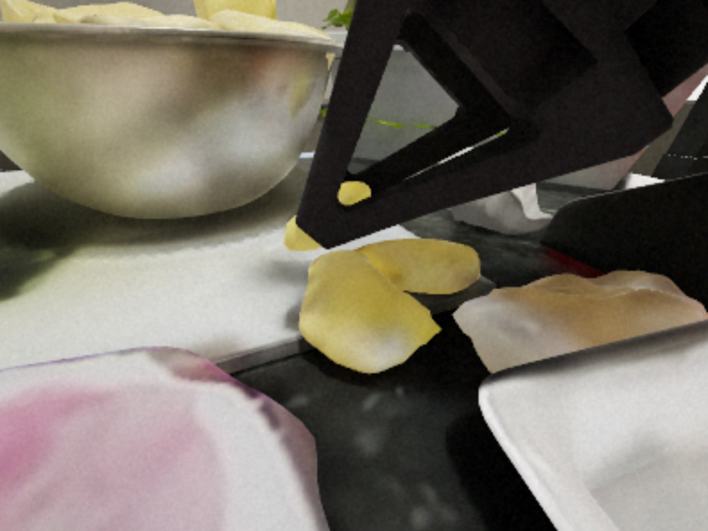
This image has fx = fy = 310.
Prompt: Which is further into the scene, the steel bowl near 214,103 or the point at 43,490? Answer in a sentence.
Response: Of the steel bowl near 214,103 and the point at 43,490, the one with the larger depth is the steel bowl near 214,103.

Prompt: Need to know if the point at 242,451 is further from the camera than the point at 312,230. Yes or no?
Response: no

Prompt: Range to the point at 217,78? Answer in a sentence.
Response: Relative to the camera, the point at 217,78 sits at a depth of 14.9cm.

Prompt: What distance separates the point at 543,22 from the camera? Answer in a sentence.
Response: The range from the camera to the point at 543,22 is 6.3cm.

Prompt: I need to know: is the point at 472,384 over 26cm from the camera? Yes or no?
Response: no

Prompt: Estimate depth: the point at 237,467. Answer in a sentence.
Response: Seen from the camera, the point at 237,467 lies at a depth of 7.0cm.

